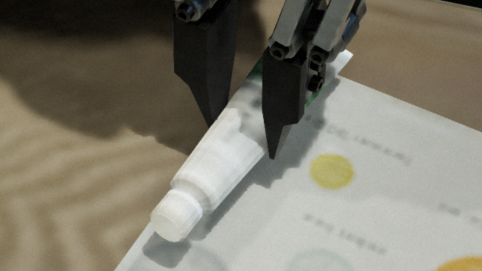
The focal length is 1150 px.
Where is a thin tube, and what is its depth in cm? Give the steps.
Pixel: (247, 146)
Edge pixels: (213, 122), (261, 157)
Span in pixels = sqrt((261 - 213)**2 + (157 - 122)**2) = 59 px
Real span ~ 2.0 cm
Depth = focal length * real span / span in pixels = 1150 * 2.0 / 59 = 39.0 cm
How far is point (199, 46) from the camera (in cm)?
36.2
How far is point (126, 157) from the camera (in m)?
0.426
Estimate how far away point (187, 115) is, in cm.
43.9
